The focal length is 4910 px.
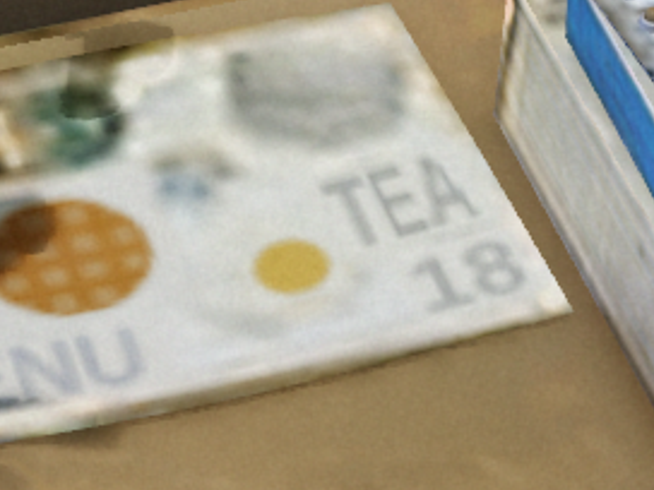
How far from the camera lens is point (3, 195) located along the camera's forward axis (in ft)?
4.667

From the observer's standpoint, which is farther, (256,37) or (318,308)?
(256,37)

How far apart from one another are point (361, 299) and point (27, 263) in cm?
9.6

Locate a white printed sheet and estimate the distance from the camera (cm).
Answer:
[58, 313], 138.4 cm

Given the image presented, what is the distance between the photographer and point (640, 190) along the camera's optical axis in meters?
1.358

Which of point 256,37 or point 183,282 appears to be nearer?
point 183,282

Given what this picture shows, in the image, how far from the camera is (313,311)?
4.557 feet

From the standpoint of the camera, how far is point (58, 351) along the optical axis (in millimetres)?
1371

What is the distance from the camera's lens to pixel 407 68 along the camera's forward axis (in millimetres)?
1476

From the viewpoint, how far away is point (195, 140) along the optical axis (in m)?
1.446

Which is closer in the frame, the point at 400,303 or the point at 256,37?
the point at 400,303

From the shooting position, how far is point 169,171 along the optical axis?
143.4cm

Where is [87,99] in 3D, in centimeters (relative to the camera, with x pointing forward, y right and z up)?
(145.9, -7.1, 4.3)

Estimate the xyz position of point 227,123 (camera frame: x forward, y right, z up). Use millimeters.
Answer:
(1452, -30, 36)

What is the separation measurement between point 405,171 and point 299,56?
0.062 meters

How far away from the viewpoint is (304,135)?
4.755 feet

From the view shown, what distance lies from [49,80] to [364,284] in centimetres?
13.0

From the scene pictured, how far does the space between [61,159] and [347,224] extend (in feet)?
0.287
